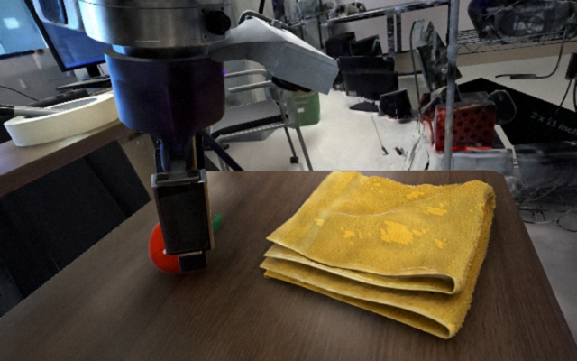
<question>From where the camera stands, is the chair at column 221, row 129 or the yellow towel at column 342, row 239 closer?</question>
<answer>the yellow towel</answer>
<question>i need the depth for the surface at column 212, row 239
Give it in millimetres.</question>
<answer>227 mm</answer>
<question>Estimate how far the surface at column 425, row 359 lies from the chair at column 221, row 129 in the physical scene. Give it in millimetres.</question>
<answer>1559 mm</answer>
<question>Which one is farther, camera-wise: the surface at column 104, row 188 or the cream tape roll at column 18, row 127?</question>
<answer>the surface at column 104, row 188</answer>
